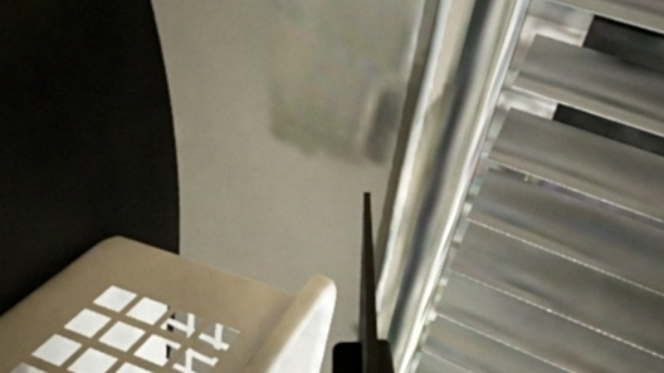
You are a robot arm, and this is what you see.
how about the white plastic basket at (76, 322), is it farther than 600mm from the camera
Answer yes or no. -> No
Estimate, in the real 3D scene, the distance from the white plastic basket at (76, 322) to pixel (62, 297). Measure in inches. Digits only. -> 2.2
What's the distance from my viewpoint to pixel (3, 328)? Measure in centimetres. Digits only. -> 26.0
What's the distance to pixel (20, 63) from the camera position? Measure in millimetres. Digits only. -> 237
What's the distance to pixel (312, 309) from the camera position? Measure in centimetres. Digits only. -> 26.8
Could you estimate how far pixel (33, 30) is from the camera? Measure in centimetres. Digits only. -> 23.7
